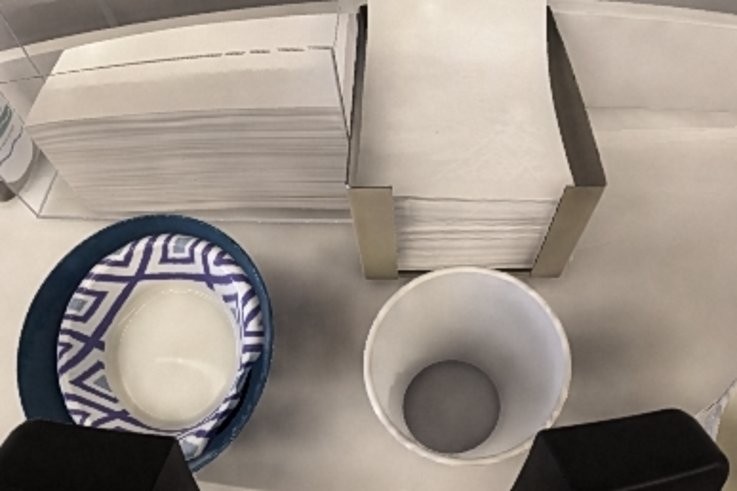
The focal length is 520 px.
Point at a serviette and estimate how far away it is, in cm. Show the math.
Location: (425, 134)
Opposite edges: (361, 95), (552, 98)
Size in pixels = √((552 - 361)² + (98 - 95)²) = 191 px
Actual size ≈ 12.5 cm
Depth = focal length · actual size / size in pixels = 520 · 12.5 / 191 = 34.0 cm
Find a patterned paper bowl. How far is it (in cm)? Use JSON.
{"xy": [160, 341], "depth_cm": 32.7}
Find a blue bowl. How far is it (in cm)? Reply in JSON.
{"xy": [48, 320], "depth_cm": 30.4}
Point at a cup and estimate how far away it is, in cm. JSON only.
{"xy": [480, 368], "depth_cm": 30.1}
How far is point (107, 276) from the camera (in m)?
0.33
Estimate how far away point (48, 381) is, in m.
0.29
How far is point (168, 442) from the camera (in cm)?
4.5
